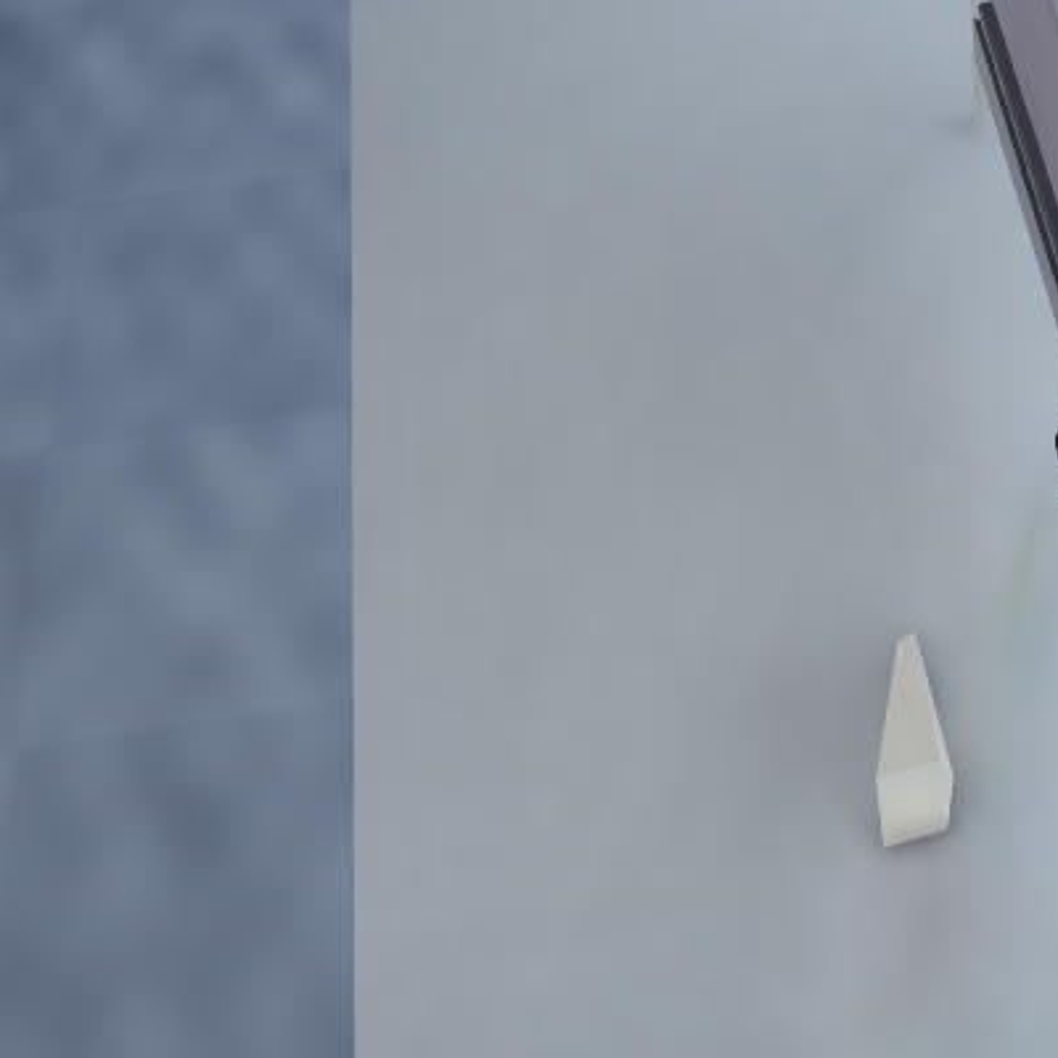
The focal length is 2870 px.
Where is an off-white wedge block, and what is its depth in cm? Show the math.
Pixel: (916, 813)
Opposite edges: (900, 640), (920, 838)
Size in the image = √((920 - 900)² + (838 - 640)²) = 199 px
True size ≈ 13.9 cm
Distance = focal length · true size / size in the image = 2870 · 13.9 / 199 = 200.5 cm
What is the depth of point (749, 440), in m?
2.246
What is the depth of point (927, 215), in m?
2.440
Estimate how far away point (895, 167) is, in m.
2.493
